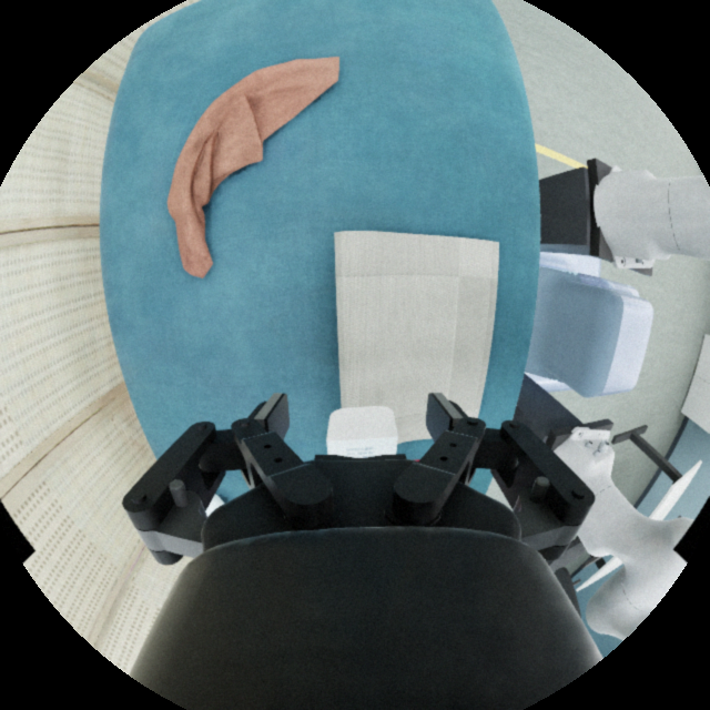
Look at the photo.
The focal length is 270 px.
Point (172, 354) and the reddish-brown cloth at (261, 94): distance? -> 40.3 cm
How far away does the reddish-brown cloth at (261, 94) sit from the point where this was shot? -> 22.0 cm
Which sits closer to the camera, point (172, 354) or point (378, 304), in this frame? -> point (378, 304)
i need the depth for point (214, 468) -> 9.7 cm
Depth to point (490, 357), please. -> 36.4 cm
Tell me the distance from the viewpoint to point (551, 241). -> 38.7 cm
